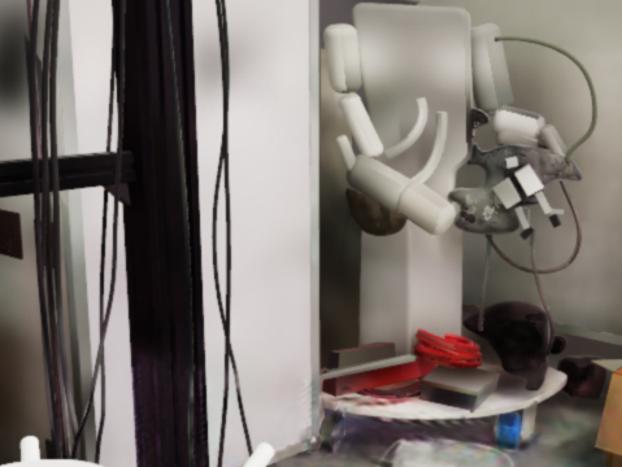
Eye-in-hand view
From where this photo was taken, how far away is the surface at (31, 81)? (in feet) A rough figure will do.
4
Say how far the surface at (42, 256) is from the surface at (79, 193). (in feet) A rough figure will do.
3
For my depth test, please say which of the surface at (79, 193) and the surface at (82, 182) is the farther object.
surface at (79, 193)
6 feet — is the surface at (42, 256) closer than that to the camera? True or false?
True.
